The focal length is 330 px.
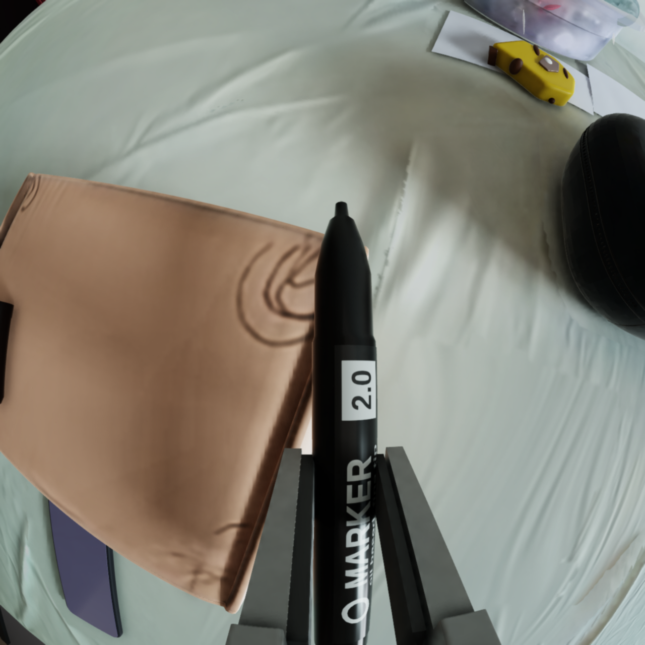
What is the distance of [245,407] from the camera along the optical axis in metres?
0.097

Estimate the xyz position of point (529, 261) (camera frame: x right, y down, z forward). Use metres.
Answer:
(0.158, -0.046, 0.214)

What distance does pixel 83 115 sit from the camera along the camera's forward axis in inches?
10.00

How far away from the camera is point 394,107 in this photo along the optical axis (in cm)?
23.8

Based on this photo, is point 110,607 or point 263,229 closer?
point 263,229

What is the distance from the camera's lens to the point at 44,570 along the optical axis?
0.581 feet

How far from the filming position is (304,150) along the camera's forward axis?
0.232m

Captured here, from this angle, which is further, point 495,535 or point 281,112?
point 281,112

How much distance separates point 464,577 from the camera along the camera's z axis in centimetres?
17.8

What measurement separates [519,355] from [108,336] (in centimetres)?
24.0

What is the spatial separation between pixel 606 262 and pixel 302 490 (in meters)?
0.219

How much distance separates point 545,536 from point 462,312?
0.196 metres

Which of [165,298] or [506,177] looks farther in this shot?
[506,177]

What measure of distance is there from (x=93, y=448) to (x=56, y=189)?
12.8cm

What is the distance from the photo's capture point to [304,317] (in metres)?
0.101

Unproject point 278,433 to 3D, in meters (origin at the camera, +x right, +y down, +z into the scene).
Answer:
(-0.014, 0.035, 0.098)

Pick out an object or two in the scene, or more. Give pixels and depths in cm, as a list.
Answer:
- black marker pen [350, 337]: 7.0 cm
- yellow tape measure [517, 62]: 21.9 cm
- white paper sheet [467, 31]: 25.8 cm

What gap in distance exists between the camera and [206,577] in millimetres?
88
